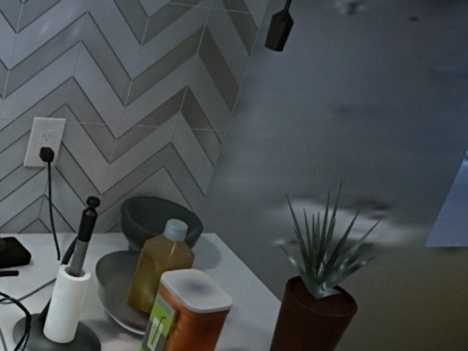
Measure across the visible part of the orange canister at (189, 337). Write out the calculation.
Actual size ≈ 14.0 cm
Edge pixels: (148, 322), (215, 347)
Size in the image = √((215 − 148)² + (347 − 322)²) = 72 px
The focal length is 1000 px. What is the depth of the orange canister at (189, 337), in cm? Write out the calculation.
Depth = focal length × actual size / size in the image = 1000 × 14.0 / 72 = 194.4 cm
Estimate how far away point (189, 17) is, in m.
2.242
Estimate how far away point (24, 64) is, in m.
2.127
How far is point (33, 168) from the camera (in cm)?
228.1
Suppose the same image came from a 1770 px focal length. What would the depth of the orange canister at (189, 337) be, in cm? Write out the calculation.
Depth = focal length × actual size / size in the image = 1770 × 14.0 / 72 = 344.2 cm
